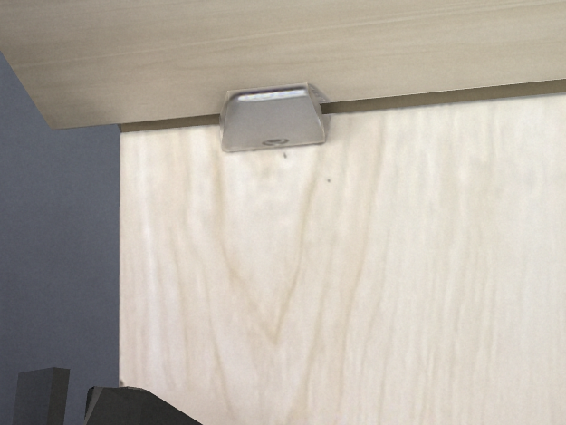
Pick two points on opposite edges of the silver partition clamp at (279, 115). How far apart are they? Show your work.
Actual span ≈ 4.5 cm
Edges: (219, 122), (321, 111)
Span in the image = √((321 − 219)² + (122 − 111)²) = 103 px
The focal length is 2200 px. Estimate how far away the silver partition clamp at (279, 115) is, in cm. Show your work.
Distance from the camera = focal length × actual span ÷ span in the image = 2200 × 4.5 ÷ 103 = 96.1 cm
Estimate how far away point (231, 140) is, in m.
0.96
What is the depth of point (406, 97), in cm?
98.7
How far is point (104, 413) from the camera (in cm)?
76.0
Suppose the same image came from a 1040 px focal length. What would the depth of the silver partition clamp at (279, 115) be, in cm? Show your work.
Distance from the camera = focal length × actual span ÷ span in the image = 1040 × 4.5 ÷ 103 = 45.4 cm
